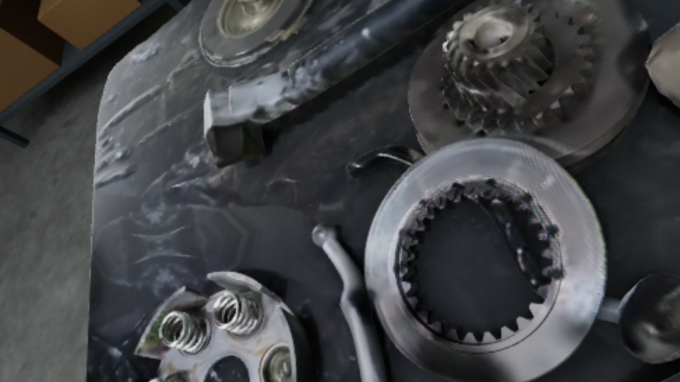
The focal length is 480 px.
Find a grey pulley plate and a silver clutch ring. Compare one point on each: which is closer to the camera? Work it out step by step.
Grey pulley plate: pixel (249, 10), depth ≈ 36.5 cm
Silver clutch ring: pixel (567, 301), depth ≈ 16.5 cm
Compare the depths: 16.5 < 36.5
Answer: silver clutch ring
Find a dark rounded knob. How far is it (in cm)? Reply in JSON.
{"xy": [644, 319], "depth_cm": 15.6}
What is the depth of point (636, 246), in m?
0.18
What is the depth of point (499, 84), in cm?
18.4
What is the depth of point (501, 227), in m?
0.20
